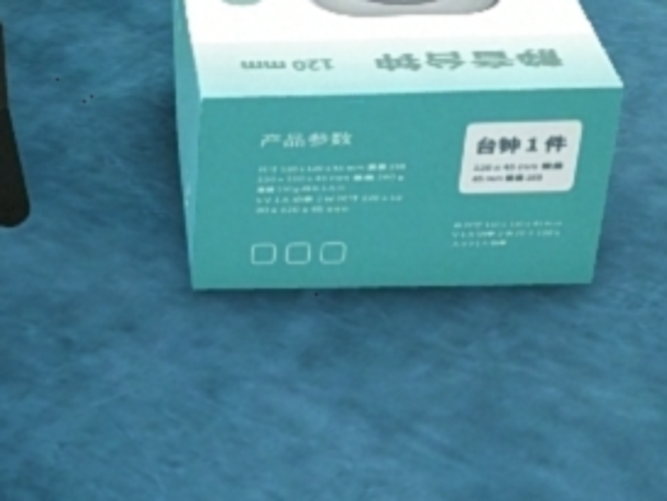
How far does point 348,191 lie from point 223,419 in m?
0.106

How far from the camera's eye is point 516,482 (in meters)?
0.629

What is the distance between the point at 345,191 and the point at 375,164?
17mm

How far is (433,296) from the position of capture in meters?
0.713

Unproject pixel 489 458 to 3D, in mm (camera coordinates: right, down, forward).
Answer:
(58, 77, 639)

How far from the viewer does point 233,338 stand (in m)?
0.685

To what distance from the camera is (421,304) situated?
70.9 centimetres

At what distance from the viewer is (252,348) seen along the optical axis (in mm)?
680

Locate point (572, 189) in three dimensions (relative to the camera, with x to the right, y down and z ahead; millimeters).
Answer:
(97, -25, 695)

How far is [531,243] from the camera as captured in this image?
709 millimetres

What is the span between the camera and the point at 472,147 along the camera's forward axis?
2.219 ft

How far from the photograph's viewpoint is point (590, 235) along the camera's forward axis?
710mm

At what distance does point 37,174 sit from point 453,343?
0.211m

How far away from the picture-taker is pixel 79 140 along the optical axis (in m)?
0.792

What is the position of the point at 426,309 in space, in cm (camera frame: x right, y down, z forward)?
(3.8, 2.4, 70.7)
